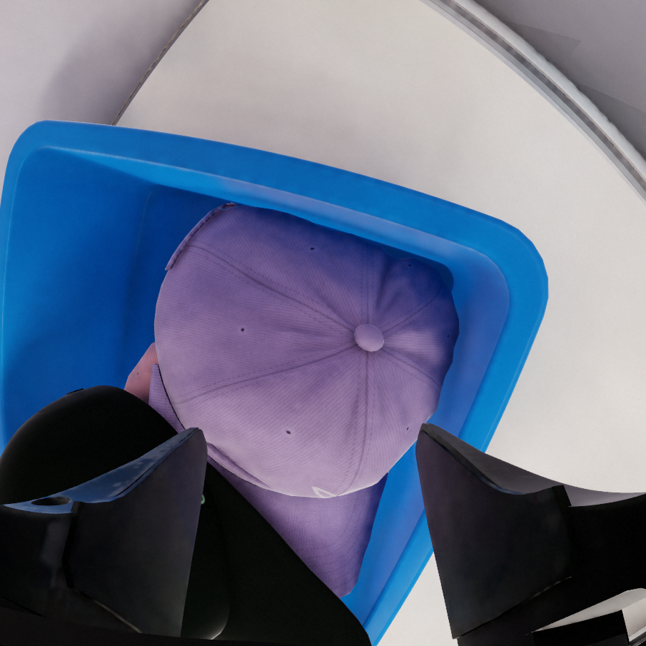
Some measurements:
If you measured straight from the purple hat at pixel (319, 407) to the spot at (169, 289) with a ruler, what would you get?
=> 115 mm.
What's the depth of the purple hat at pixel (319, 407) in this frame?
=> 175 mm.
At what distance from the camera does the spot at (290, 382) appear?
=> 181 mm.
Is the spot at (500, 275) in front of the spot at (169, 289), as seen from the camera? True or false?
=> True.
